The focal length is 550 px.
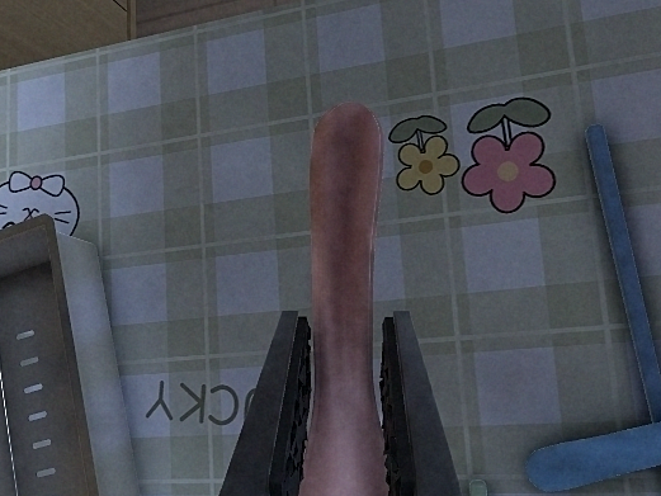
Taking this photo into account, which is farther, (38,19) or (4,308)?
(38,19)

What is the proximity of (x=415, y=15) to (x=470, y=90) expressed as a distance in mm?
51

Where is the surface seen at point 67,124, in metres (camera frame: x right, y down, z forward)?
(-0.157, -0.073, 0.344)

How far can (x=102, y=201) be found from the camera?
0.328 metres

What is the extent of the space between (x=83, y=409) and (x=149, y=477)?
0.058m

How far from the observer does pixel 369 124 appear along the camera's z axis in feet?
0.427

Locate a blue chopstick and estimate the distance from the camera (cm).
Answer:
[610, 199], 24.0 cm

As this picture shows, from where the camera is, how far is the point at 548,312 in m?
0.247

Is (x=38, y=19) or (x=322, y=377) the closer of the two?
(x=322, y=377)

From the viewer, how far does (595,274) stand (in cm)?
24.4

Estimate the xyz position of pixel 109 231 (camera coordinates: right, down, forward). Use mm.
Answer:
(-126, -9, 324)

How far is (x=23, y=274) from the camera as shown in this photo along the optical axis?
1.099 feet

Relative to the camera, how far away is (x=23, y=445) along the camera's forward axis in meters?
0.317

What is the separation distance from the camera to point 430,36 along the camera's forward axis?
0.285 m

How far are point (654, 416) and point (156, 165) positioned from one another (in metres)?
0.279

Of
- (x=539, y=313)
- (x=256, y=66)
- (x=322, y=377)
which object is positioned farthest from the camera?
(x=256, y=66)

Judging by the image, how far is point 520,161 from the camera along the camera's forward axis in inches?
10.31

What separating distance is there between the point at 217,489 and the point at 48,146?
22.6 cm
